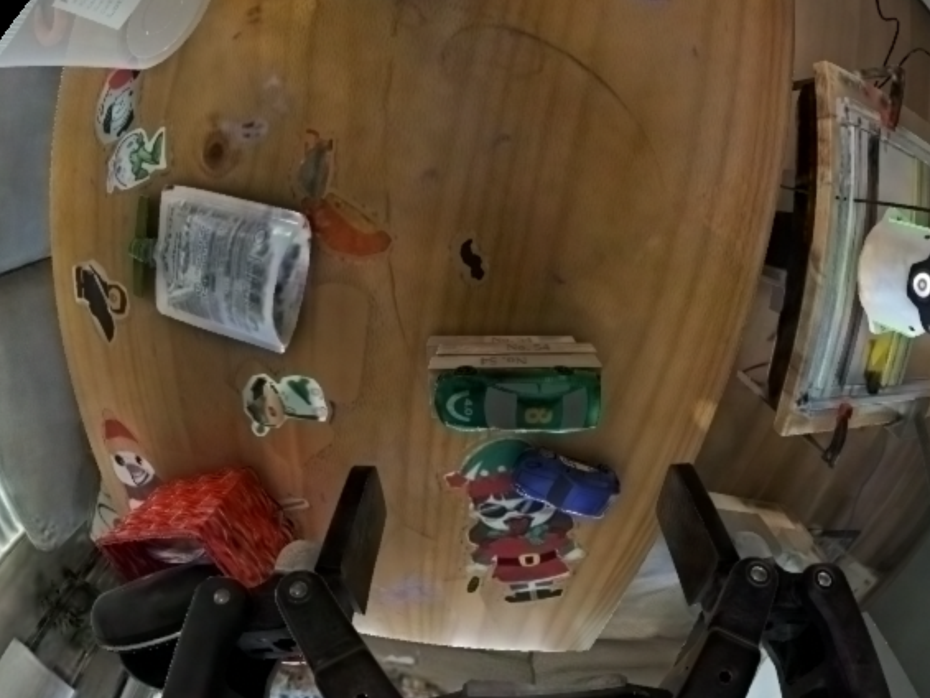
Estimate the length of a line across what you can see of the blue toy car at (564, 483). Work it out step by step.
Physical size ≈ 3.2 cm
Opposite edges: (557, 508), (572, 457)
Size in pixels = √((572 - 557)² + (508 - 457)²) = 53 px
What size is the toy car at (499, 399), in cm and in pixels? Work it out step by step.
Physical size ≈ 6.9 cm
Opposite edges: (434, 399), (600, 399)
Size in pixels = 600 - 434 = 166 px
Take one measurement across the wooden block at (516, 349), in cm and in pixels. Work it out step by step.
Physical size ≈ 7.5 cm
Opposite edges: (438, 349), (595, 349)
Size in pixels = 595 - 438 = 157 px
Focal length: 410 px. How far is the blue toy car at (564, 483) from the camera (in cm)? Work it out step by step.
Distance from the camera = focal length · physical size / size in pixels = 410 · 3.2 / 53 = 24.8 cm
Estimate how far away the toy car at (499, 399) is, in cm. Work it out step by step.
Distance from the camera = focal length · physical size / size in pixels = 410 · 6.9 / 166 = 17.0 cm
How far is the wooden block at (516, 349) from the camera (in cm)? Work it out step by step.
Distance from the camera = focal length · physical size / size in pixels = 410 · 7.5 / 157 = 19.6 cm
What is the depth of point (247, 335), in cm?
19.7
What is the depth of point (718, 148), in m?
0.17
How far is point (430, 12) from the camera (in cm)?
14.4
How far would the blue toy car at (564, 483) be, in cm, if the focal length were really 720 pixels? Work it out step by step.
Distance from the camera = focal length · physical size / size in pixels = 720 · 3.2 / 53 = 43.5 cm
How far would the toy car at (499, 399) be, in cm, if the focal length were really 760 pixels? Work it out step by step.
Distance from the camera = focal length · physical size / size in pixels = 760 · 6.9 / 166 = 31.6 cm
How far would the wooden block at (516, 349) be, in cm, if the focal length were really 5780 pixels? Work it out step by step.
Distance from the camera = focal length · physical size / size in pixels = 5780 · 7.5 / 157 = 276.1 cm
